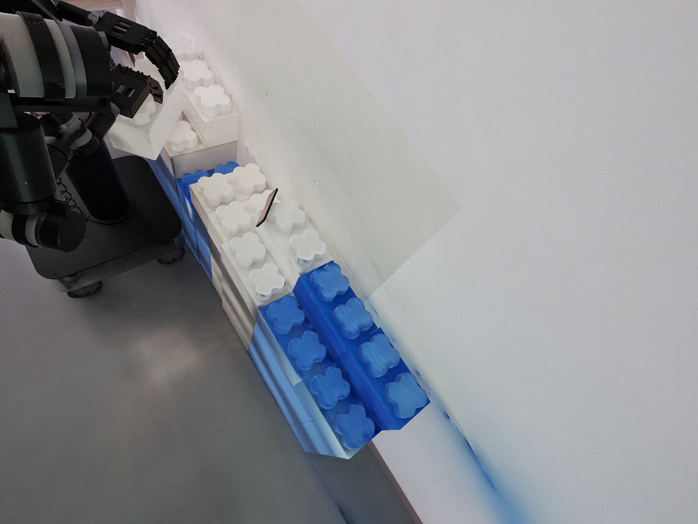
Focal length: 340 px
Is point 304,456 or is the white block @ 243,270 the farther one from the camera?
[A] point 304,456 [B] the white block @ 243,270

[A]

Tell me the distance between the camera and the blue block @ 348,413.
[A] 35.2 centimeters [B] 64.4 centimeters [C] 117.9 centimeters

[C]

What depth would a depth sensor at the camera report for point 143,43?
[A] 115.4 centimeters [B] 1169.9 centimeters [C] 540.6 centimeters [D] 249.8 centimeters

[A]

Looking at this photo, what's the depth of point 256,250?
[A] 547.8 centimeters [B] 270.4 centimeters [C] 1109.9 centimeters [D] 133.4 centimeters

[D]

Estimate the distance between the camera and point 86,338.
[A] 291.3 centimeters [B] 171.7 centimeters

[B]

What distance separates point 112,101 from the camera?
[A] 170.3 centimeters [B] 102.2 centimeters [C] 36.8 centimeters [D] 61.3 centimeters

[B]

